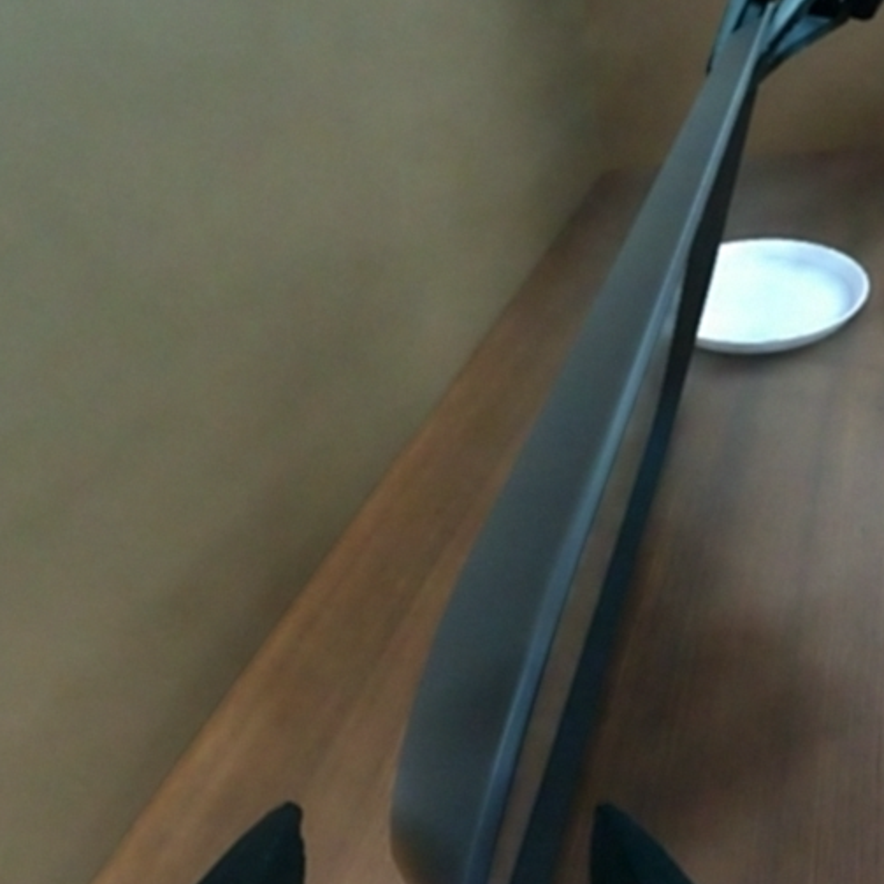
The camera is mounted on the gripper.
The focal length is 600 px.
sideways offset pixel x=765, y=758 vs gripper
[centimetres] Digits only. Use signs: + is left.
-16.4
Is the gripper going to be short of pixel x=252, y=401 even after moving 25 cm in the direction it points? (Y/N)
Y.
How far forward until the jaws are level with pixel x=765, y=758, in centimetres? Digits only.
19.3
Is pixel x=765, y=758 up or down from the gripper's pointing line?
down
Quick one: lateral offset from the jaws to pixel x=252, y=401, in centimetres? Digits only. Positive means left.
+13.0
